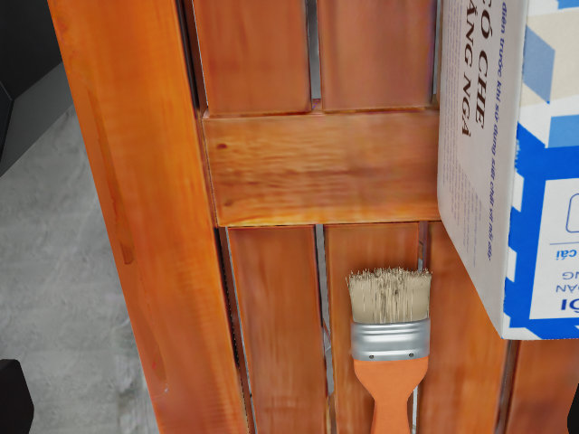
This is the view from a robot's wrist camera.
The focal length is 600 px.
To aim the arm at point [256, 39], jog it two centimetres to the left and three centimetres up.
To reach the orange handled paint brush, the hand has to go right.
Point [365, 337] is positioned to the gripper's right.
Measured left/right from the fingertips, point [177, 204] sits five centimetres to the left.
